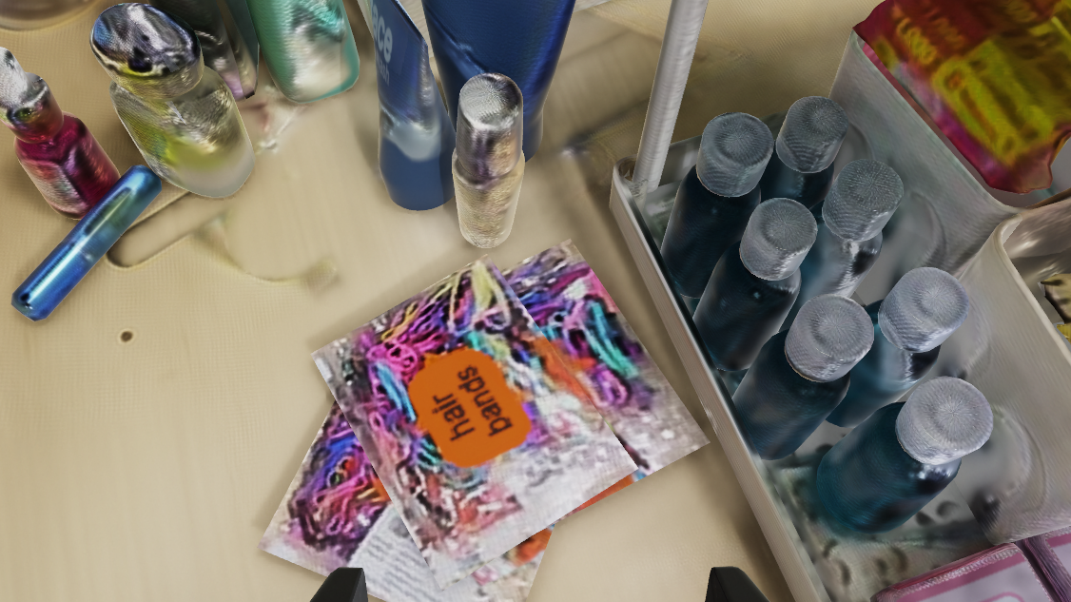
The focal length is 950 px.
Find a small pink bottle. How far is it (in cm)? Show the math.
Pixel: (79, 161)
Endpoints: (13, 147), (63, 111)
Size in pixels = √((63 − 13)² + (147 − 111)²) = 62 px
Actual size ≈ 2.7 cm
Depth = focal length × actual size / size in pixels = 950 × 2.7 / 62 = 41.4 cm
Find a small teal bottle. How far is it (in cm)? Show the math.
Pixel: (886, 453)
Endpoints: (872, 413), (939, 493)
Size in pixels = √((939 − 872)² + (493 − 413)²) = 104 px
Actual size ≈ 3.3 cm
Depth = focal length × actual size / size in pixels = 950 × 3.3 / 104 = 30.1 cm
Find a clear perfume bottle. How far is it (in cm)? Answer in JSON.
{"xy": [207, 140], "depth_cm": 39.2}
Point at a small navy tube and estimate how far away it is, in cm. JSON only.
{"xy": [430, 138], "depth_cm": 37.9}
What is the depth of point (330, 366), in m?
0.39
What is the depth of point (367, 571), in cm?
35.0
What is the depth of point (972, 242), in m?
0.32
